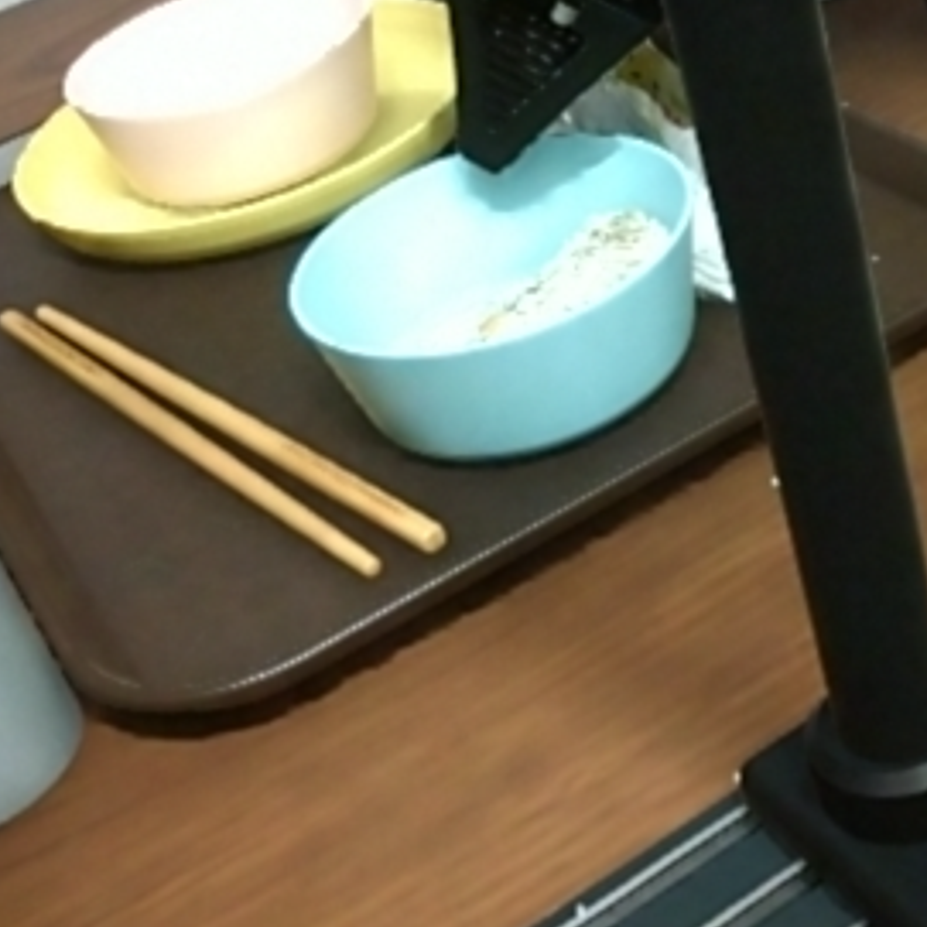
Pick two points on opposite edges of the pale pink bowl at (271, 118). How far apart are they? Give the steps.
Physical span ~ 10.5 cm
Edges: (96, 138), (372, 46)
Span in pixels = sqrt((372 - 96)**2 + (138 - 46)**2) = 291 px
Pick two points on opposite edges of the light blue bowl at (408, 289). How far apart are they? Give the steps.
Physical span ~ 10.6 cm
Edges: (318, 348), (694, 257)
Span in pixels = sqrt((694 - 318)**2 + (348 - 257)**2) = 387 px
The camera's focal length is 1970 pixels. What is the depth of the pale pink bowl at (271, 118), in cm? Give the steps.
Depth = focal length * physical span / span in pixels = 1970 * 10.5 / 291 = 71.1 cm
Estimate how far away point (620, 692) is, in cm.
46.7
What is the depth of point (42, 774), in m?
0.48
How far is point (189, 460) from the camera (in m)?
0.59
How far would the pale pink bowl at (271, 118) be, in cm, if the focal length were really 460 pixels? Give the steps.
Depth = focal length * physical span / span in pixels = 460 * 10.5 / 291 = 16.6 cm
